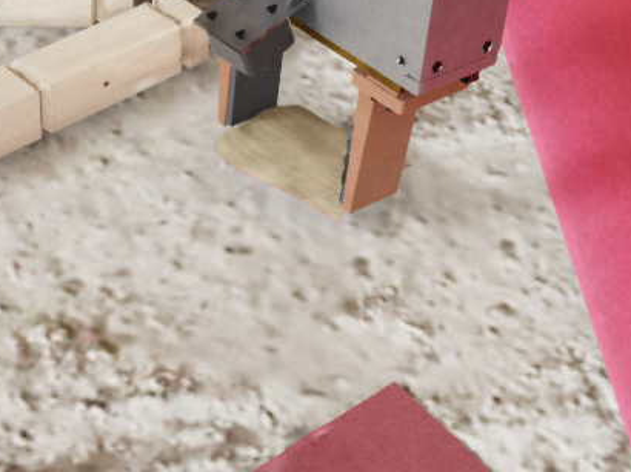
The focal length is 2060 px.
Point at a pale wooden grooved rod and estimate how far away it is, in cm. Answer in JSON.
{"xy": [70, 79], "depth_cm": 85.2}
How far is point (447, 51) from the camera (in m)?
0.750
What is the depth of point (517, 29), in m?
0.954
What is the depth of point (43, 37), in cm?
91.6
